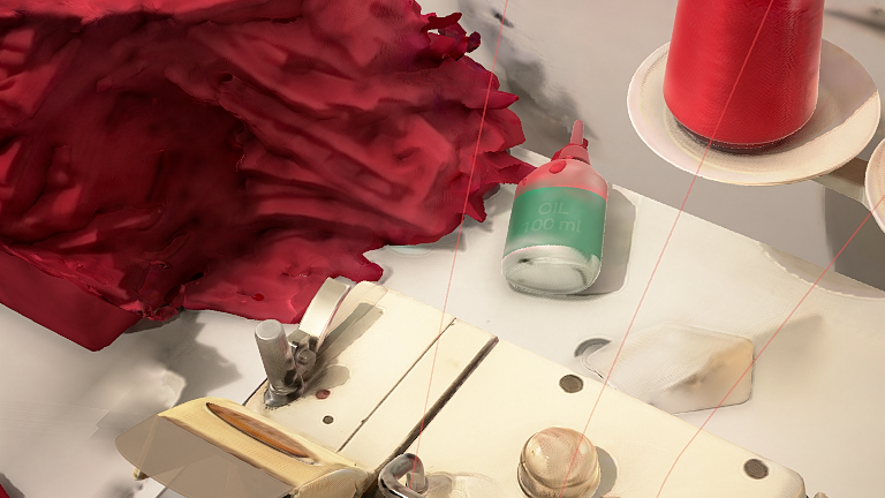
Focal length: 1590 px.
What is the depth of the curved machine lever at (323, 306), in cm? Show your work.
Physical size: about 2.3 cm
Edge pixels: (309, 334), (338, 280)
Size in the image = sqrt((338 - 309)^2 + (334 - 280)^2) = 61 px
Distance from the camera = focal length * physical size / size in the image = 1590 * 2.3 / 61 = 60.0 cm
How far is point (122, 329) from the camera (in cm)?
86.8
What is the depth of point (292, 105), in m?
0.849
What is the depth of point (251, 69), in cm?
83.6
